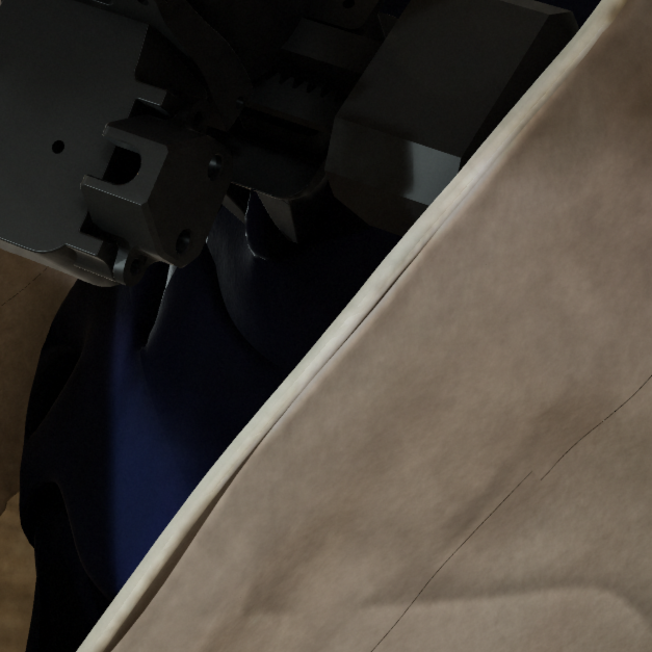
Under 79 cm from the camera, the point at (x=401, y=167)? True or false?
True.
Under 28 cm from the camera, the point at (x=529, y=202)? True or false?
False.
Under 110 cm from the camera, the point at (x=635, y=621)? True or false?
True.
Under 160 cm from the camera, the point at (x=154, y=436)? True or false?
True.
Under 98 cm from the camera, the point at (x=35, y=376)? True or false?
True.
